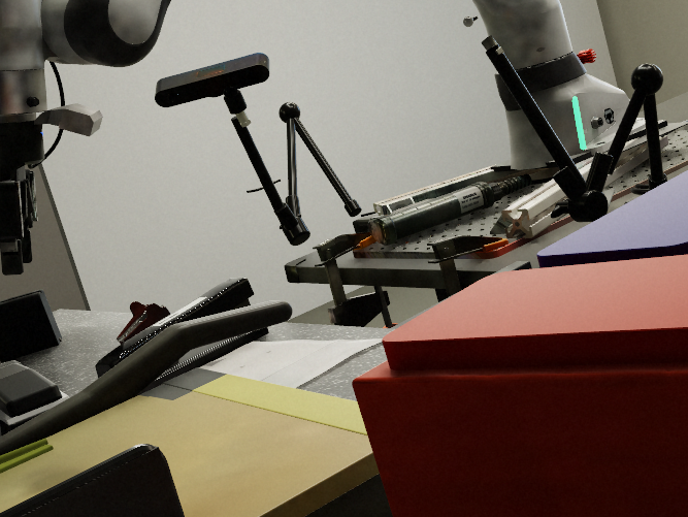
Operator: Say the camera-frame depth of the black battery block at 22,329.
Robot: 1.39 m
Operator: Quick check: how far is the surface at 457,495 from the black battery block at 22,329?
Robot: 1.04 m
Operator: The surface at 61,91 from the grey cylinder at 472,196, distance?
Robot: 0.60 m
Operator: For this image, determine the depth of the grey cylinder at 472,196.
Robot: 1.76 m
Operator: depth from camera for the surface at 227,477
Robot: 0.65 m
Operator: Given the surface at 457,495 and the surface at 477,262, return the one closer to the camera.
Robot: the surface at 457,495
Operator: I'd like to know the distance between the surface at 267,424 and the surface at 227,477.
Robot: 0.07 m
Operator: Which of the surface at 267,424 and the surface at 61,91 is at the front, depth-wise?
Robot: the surface at 267,424
